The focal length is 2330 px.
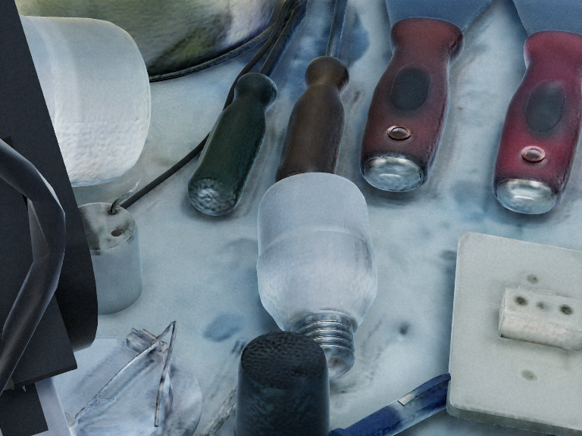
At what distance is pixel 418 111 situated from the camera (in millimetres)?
1055

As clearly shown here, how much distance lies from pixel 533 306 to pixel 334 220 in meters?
0.089

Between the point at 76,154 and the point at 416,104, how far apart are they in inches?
6.33

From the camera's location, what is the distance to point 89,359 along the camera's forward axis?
94.1cm

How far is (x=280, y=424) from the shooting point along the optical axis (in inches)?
35.47

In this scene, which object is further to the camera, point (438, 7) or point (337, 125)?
point (438, 7)

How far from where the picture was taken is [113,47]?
1.011 meters

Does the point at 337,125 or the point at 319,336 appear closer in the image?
the point at 319,336

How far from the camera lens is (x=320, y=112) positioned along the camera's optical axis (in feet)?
3.454

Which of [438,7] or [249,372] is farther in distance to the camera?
[438,7]

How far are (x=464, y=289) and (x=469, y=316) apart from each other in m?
0.016

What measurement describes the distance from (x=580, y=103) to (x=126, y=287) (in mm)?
236

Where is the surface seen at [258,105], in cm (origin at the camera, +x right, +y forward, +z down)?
(-1.5, 106.8, -5.2)

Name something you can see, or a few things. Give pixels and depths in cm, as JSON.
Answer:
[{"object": "black wire", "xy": [258, 56], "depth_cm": 111.7}, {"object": "dark green screwdriver", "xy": [219, 162], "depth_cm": 102.8}, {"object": "blue tester screwdriver", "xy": [404, 407], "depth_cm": 92.0}, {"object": "brown screwdriver", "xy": [323, 84], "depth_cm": 107.5}, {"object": "white bulb", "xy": [311, 241], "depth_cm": 94.4}]

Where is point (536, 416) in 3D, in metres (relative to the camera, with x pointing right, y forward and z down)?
(0.097, 0.922, 0.079)

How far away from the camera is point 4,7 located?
0.515m

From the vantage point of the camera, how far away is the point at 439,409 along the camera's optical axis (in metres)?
0.931

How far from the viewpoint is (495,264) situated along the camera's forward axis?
989mm
